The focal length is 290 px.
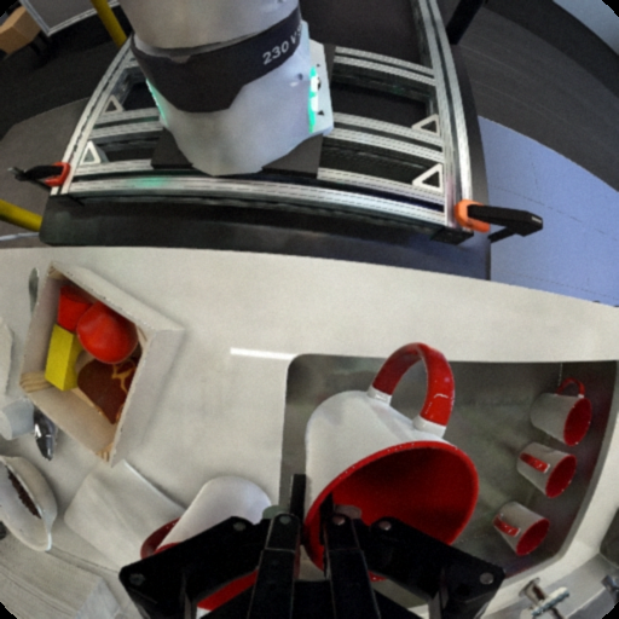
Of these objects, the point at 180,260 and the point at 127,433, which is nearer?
the point at 127,433

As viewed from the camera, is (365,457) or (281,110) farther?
(281,110)

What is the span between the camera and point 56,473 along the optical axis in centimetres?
22.9

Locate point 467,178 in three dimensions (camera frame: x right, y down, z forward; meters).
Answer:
(0.175, -0.146, 0.271)

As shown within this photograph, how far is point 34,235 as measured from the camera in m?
0.336

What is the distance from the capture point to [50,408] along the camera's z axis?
18.4 cm

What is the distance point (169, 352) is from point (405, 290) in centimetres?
21.5

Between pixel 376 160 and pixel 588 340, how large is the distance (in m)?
0.374

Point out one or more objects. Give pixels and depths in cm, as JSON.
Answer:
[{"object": "wooden box", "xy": [163, 334], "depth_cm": 20.0}, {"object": "red white mug", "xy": [352, 439], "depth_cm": 12.4}, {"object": "white bowl", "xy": [30, 474], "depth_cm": 20.5}]

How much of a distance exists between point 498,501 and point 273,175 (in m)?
0.702

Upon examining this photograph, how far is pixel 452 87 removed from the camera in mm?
278

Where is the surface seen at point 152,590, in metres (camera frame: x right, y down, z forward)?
(-0.048, 0.086, 0.051)

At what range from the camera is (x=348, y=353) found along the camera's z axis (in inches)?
10.02

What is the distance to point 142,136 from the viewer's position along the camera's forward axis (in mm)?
261

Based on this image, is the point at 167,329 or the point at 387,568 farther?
the point at 167,329

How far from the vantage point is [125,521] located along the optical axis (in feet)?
0.718

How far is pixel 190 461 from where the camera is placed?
0.242 metres

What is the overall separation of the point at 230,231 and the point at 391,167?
0.196m
